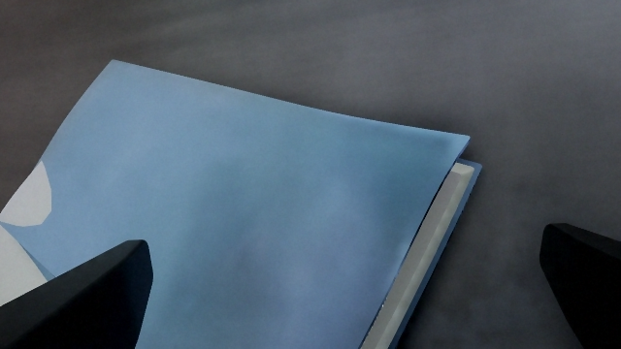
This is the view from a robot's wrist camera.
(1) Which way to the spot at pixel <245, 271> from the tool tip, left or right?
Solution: left
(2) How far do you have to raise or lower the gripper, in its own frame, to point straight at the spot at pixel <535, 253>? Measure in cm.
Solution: Down: 1.6 centimetres.
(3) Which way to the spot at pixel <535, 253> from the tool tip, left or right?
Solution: right
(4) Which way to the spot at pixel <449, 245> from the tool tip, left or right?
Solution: right
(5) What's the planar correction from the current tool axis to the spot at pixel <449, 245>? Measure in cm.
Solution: Right: 3.6 centimetres, down: 2.0 centimetres.
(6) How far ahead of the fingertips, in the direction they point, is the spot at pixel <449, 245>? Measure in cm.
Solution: About 3.8 centimetres.
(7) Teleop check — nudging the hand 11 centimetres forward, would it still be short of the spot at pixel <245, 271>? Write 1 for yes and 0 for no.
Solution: 0
